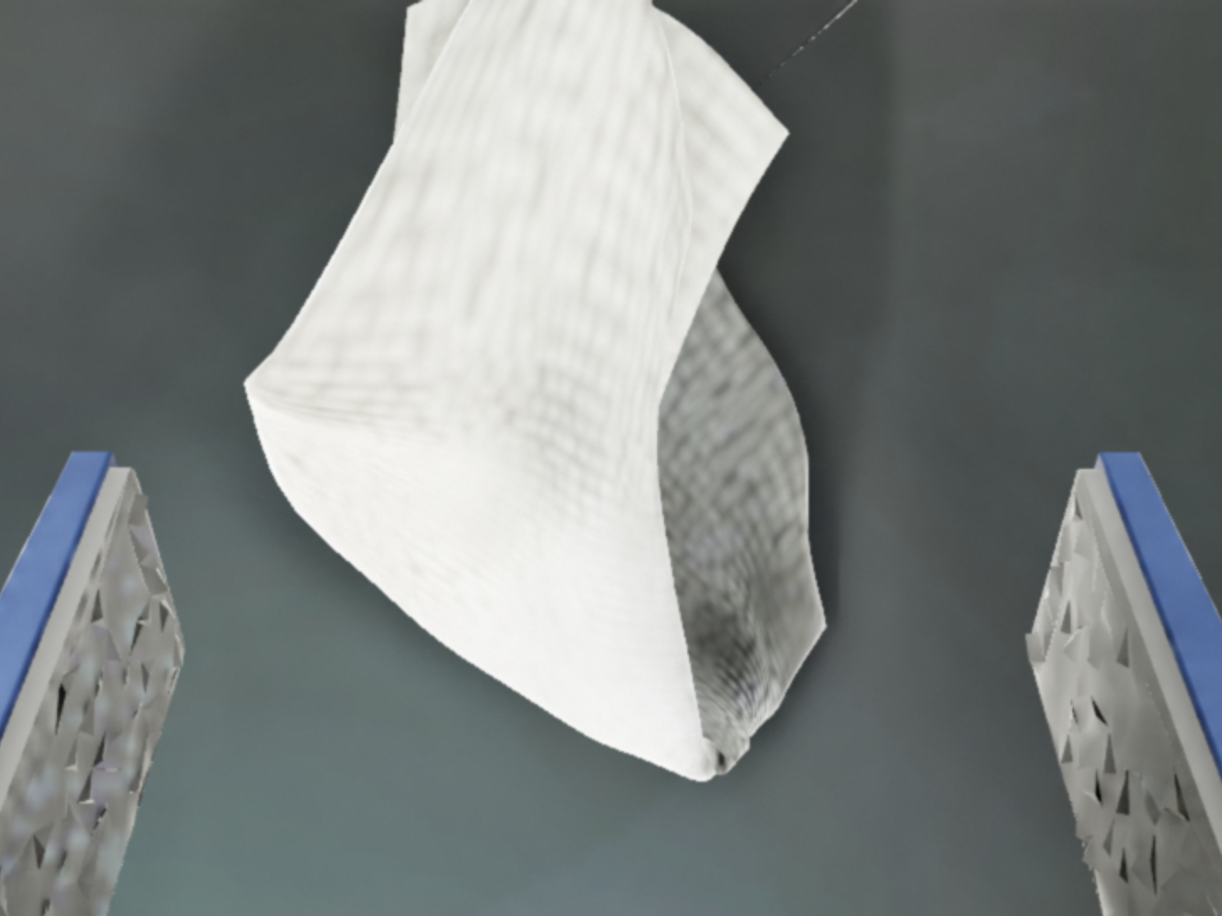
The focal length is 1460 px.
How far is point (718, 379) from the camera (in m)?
0.27
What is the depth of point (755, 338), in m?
0.27
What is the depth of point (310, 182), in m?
0.27
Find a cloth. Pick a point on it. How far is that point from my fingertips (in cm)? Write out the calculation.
Where the fingertips would meet: at (606, 561), depth ≈ 14.3 cm
Cloth: at (528, 478), depth ≈ 20.7 cm
Ahead = object depth − fingertip depth = 20.7 − 14.3 = 6.4 cm
Right of the fingertips ≈ -1.1 cm
Down from the fingertips ≈ -0.8 cm
Total distance = √(ahead² + right² + down²) = √(6.4² + (-1.1)² + (-0.8)²) = 6.5 cm
